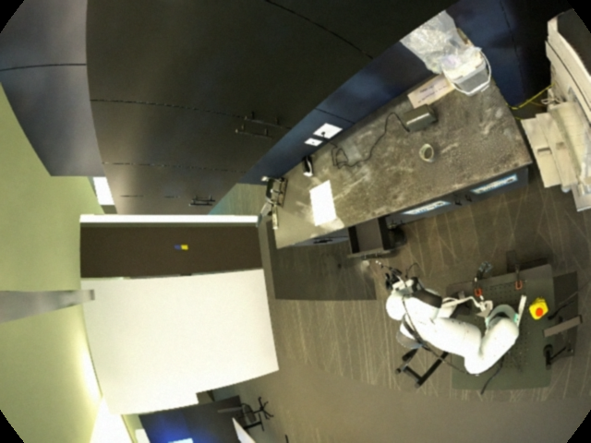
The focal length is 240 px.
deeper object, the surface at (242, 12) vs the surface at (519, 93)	the surface at (519, 93)
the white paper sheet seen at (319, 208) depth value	1.766 m
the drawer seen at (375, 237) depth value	1.540 m
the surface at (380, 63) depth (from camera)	0.925 m
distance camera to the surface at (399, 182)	1.221 m
